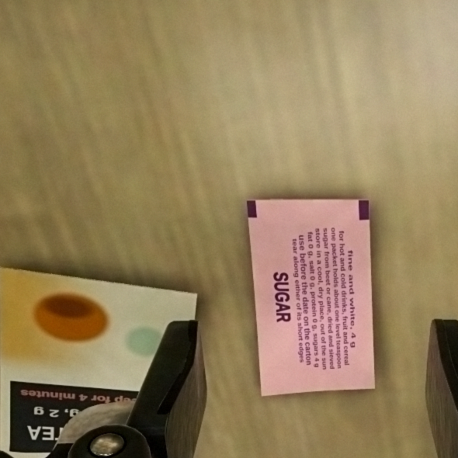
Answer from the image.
TCP to the pink packet at (x=313, y=279) along tool axis	4.2 centimeters
TCP to the spot at pixel (x=187, y=94) along tool axis	4.7 centimeters
TCP to the spot at pixel (x=309, y=133) along tool axis	4.7 centimeters
TCP to the spot at pixel (x=330, y=181) along tool axis	4.7 centimeters
the spot at pixel (x=187, y=94) L/R of the gripper	Left
the spot at pixel (x=309, y=133) in-plane TCP correction	Left by 0.1 centimeters; up by 3.7 centimeters
finger alignment to the spot at pixel (x=330, y=181)	Right by 0.4 centimeters; up by 2.4 centimeters
